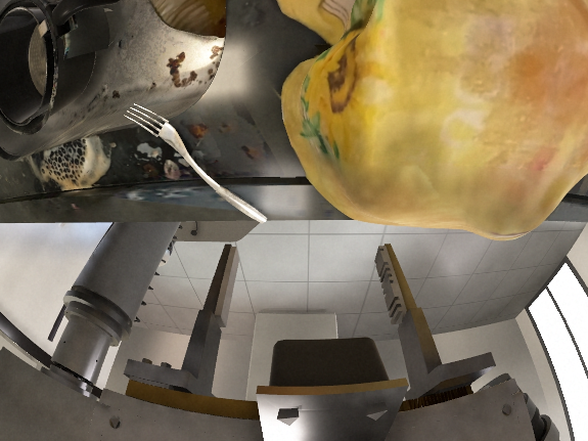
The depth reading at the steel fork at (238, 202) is twelve inches.
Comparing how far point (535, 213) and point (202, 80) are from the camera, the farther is point (202, 80).
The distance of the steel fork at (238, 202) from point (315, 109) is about six inches.
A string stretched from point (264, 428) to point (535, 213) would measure nine inches.
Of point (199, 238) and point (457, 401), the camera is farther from point (199, 238).
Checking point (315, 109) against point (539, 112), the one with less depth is point (539, 112).
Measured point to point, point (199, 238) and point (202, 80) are thirty-one inches apart.
